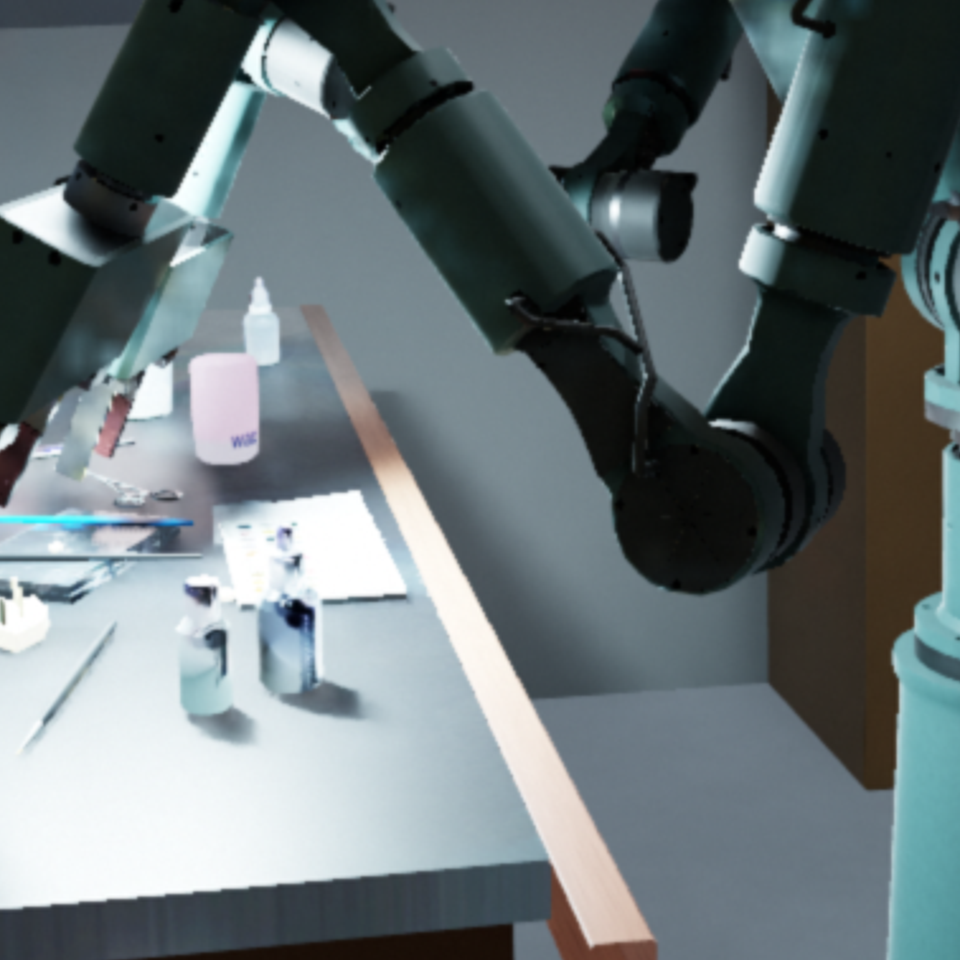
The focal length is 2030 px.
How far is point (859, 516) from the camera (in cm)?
264.7
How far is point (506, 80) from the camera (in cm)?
291.8
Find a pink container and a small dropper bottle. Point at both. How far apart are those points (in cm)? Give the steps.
Pink container: pixel (234, 402), depth ~ 143.5 cm
Small dropper bottle: pixel (295, 620), depth ~ 97.6 cm
Difference in the image plane ~ 9.3 cm
Depth difference = 143.5 - 97.6 = 45.9 cm
Total distance = sqrt(difference in the image plane**2 + depth difference**2) = sqrt(9.3**2 + 45.9**2) = 46.8 cm
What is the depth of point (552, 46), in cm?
291.8
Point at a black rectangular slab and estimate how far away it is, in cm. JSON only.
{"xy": [39, 585], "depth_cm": 114.1}
